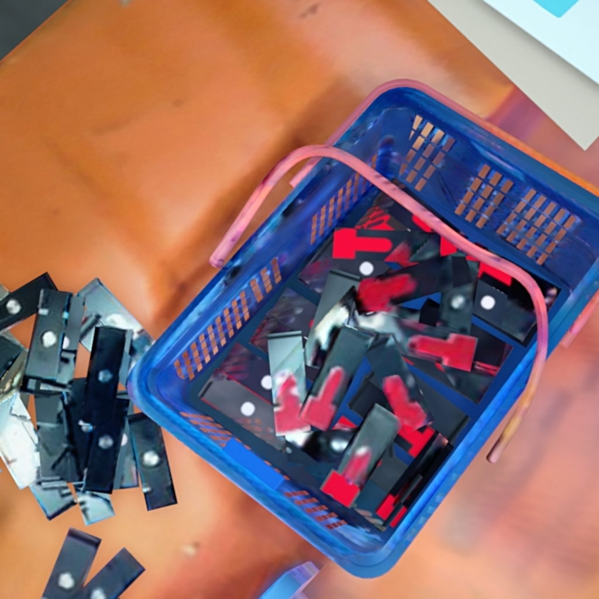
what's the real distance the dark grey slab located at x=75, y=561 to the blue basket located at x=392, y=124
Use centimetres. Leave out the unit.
33.3
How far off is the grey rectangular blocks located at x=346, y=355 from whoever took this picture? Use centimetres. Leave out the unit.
80.9
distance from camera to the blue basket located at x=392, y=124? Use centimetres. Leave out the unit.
79.3
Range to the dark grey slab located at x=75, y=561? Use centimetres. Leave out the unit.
82.6
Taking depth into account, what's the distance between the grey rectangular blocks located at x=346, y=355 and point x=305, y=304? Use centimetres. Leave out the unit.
4.3
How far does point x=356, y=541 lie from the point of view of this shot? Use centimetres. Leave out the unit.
75.6
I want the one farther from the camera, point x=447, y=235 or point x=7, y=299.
point x=7, y=299
